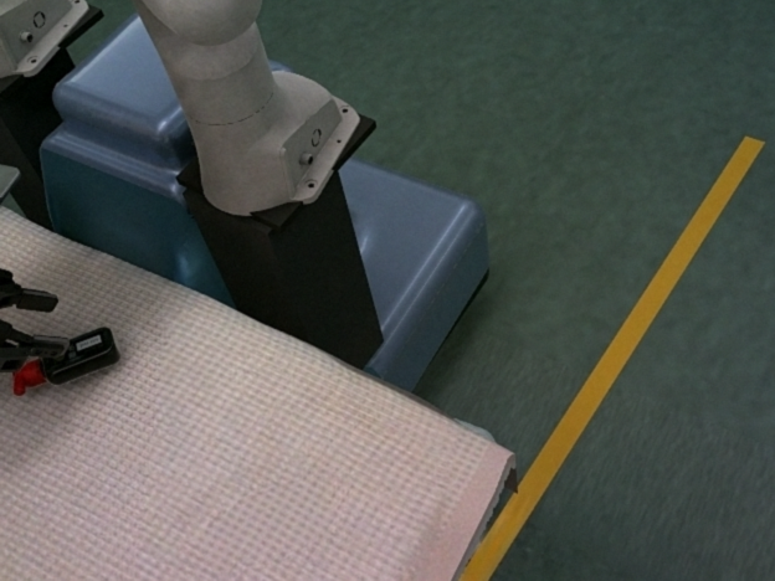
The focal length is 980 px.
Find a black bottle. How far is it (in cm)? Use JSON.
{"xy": [81, 364], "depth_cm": 106.5}
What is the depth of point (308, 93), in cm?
120.4
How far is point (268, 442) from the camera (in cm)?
102.3
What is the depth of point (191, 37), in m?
0.922
